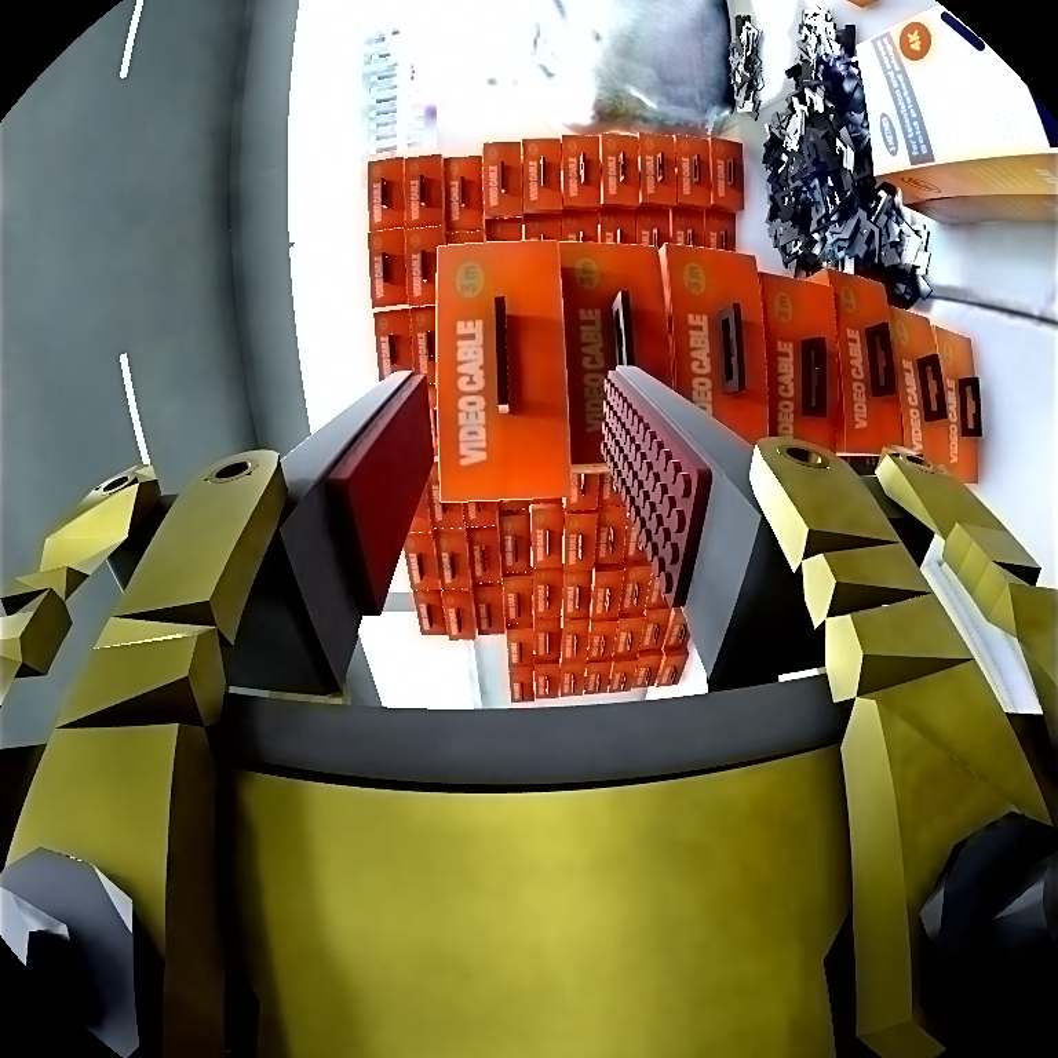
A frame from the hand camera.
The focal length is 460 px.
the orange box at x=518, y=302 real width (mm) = 45
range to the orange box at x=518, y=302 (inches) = 6
